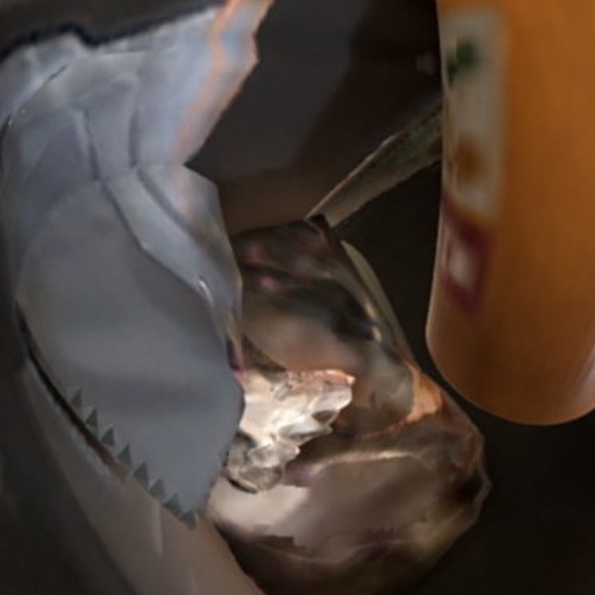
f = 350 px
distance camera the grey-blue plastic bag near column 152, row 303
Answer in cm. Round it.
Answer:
around 6 cm
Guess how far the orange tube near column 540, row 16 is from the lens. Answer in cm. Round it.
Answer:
around 3 cm
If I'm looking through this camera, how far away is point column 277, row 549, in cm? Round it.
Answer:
around 10 cm
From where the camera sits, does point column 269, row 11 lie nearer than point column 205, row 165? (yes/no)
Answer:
yes
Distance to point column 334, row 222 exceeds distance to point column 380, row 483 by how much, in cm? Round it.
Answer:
around 7 cm
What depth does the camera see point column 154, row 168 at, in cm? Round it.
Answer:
around 7 cm
